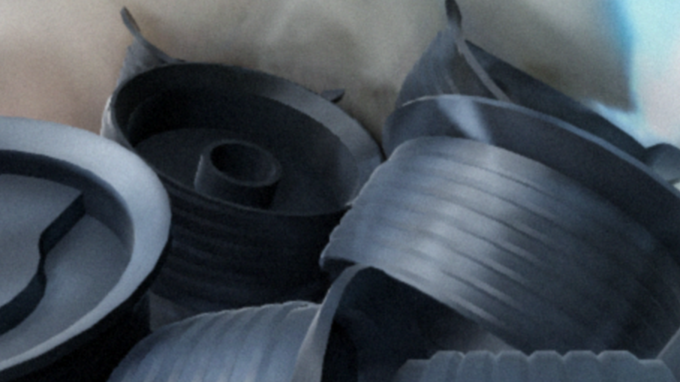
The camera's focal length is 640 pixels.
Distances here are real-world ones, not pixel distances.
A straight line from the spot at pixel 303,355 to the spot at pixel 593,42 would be 106 mm long.
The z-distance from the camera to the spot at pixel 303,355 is 78 mm.
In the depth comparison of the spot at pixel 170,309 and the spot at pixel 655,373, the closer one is the spot at pixel 655,373.
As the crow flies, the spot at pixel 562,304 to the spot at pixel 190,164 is 97 mm.
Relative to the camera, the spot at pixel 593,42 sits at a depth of 146 mm.
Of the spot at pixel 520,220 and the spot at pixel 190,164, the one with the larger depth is the spot at pixel 190,164.
